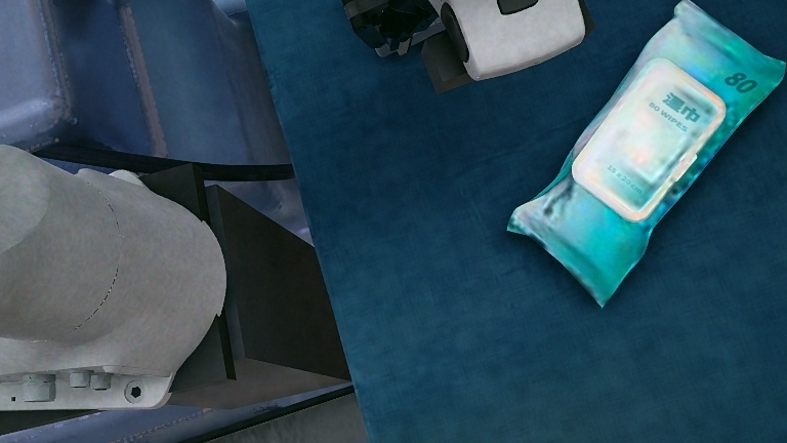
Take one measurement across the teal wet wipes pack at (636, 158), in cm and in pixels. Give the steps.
Actual size ≈ 20.1 cm
Opposite edges: (557, 260), (735, 34)
Size in the image = √((735 - 557)² + (260 - 34)²) = 288 px
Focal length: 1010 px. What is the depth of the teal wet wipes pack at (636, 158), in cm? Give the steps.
Distance from the camera = focal length × actual size / size in the image = 1010 × 20.1 / 288 = 70.5 cm
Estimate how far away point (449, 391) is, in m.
0.728
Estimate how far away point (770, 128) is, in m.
0.719
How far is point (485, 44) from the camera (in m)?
0.517
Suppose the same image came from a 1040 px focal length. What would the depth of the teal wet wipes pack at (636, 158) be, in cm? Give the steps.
Distance from the camera = focal length × actual size / size in the image = 1040 × 20.1 / 288 = 72.6 cm
